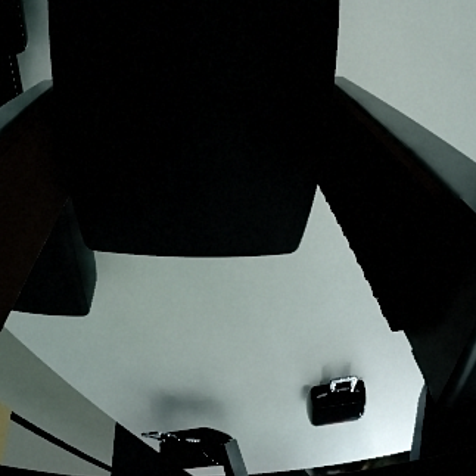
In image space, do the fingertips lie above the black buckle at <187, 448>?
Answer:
Yes.
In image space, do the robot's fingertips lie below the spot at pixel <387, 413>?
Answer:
No.
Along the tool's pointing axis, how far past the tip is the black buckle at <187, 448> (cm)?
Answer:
Only counting the approach direction, the black buckle at <187, 448> is forward of the fingertip plane by 11 cm.
